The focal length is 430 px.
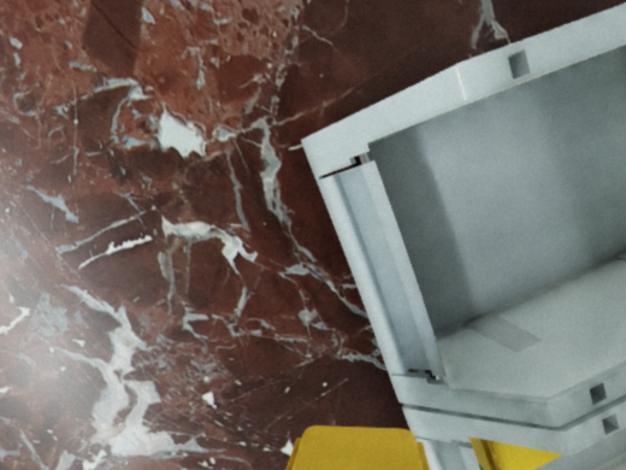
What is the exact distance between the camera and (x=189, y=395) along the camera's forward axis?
0.197m

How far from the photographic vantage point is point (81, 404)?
0.191 metres

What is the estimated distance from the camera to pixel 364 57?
193 millimetres

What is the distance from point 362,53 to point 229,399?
0.555 feet

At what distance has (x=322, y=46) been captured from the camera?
0.623 feet

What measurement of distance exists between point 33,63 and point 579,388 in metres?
0.233

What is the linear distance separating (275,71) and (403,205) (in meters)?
0.081

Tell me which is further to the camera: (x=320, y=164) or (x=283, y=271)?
(x=283, y=271)

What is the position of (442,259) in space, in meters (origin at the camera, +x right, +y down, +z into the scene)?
(0.064, 0.012, 0.204)

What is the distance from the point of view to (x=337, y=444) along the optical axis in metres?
0.092

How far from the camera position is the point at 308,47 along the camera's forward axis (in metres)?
0.189

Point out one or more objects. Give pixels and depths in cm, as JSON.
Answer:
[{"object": "white storage bin", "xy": [533, 239], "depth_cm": 20.9}]

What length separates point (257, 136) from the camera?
190 mm

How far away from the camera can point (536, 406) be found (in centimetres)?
13.6

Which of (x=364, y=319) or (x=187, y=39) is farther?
(x=364, y=319)

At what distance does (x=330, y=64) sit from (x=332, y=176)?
6.1 centimetres

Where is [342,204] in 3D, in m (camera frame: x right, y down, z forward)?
(0.012, -0.011, 0.162)
